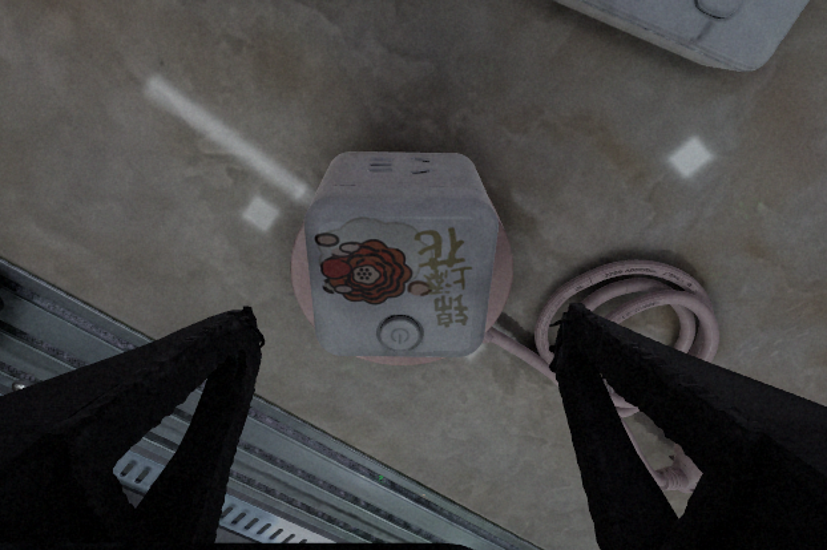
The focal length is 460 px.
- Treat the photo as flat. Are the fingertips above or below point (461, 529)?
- above
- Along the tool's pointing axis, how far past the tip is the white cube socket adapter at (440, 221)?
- 25 millimetres
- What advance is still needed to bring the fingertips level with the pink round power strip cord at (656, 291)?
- 103 millimetres
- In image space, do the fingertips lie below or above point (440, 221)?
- below
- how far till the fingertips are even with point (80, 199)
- 113 millimetres
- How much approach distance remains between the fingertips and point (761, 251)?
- 112 millimetres
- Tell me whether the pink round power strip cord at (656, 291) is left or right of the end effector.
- right
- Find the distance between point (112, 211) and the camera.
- 223 millimetres
